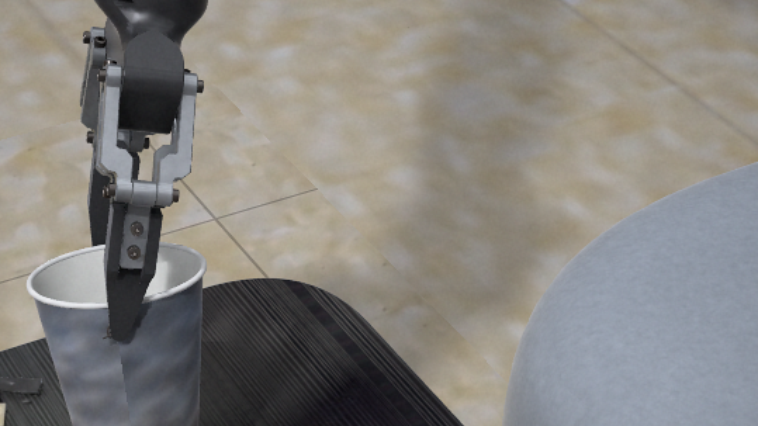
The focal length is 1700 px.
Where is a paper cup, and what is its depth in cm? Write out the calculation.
Location: (152, 381)
Edges: (50, 355), (200, 355)
Apparent span = 200 - 50 = 150 px
True span: about 6.5 cm
Depth = focal length * true span / apparent span = 1700 * 6.5 / 150 = 73.7 cm
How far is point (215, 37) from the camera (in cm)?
169.7
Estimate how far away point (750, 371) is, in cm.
88.5
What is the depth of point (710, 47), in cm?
170.8
